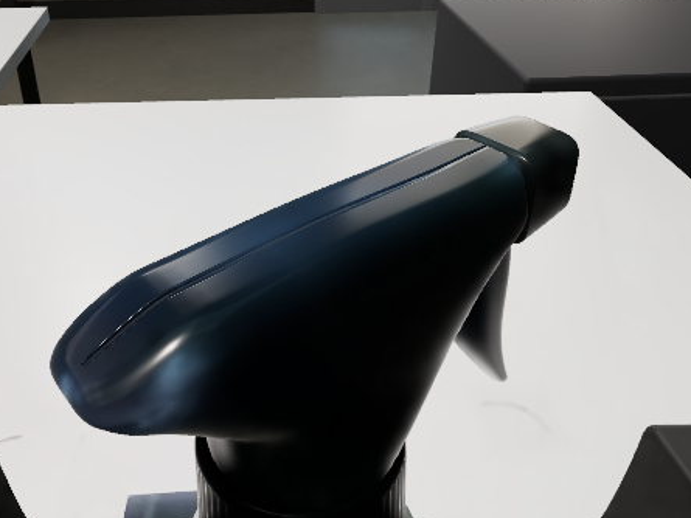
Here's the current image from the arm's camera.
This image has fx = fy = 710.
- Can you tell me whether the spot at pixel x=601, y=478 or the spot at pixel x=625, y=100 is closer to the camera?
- The spot at pixel x=601, y=478.
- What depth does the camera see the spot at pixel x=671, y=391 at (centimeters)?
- 48 centimeters.
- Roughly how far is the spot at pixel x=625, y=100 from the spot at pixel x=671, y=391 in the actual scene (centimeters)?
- 78 centimeters.
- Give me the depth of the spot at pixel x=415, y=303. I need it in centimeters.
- 9 centimeters.
